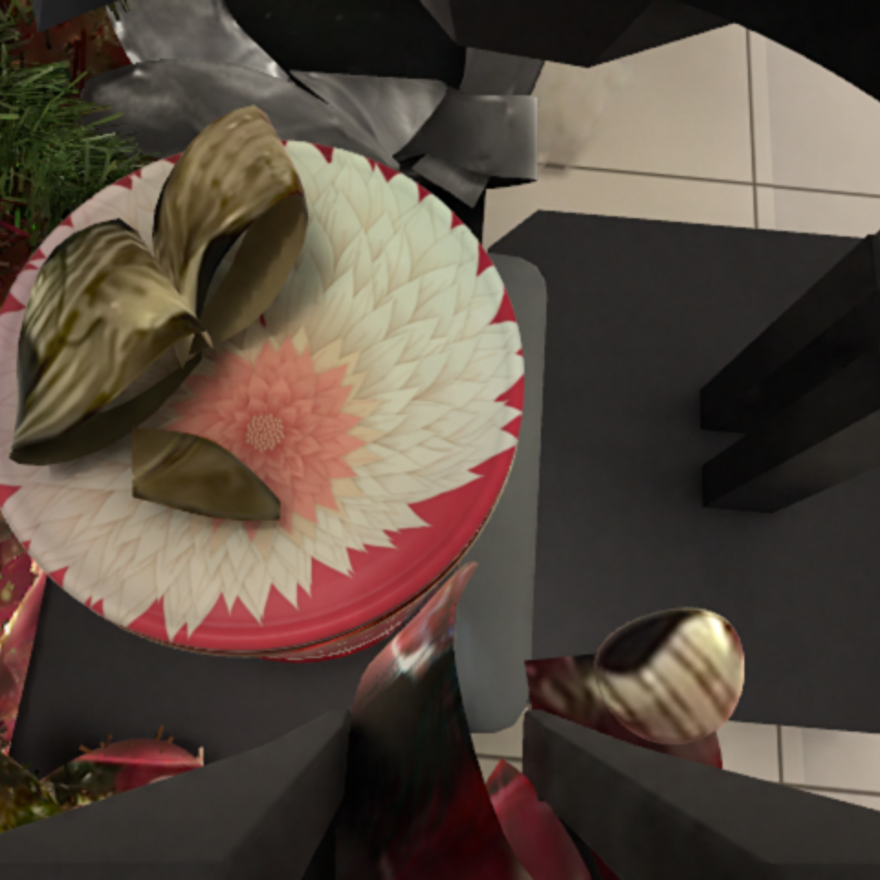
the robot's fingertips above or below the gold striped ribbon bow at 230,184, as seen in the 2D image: below
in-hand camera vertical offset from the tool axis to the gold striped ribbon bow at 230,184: 0.097 m up
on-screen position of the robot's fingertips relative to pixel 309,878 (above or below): above
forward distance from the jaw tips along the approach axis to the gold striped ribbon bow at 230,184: 0.106 m
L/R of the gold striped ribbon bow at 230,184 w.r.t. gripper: left
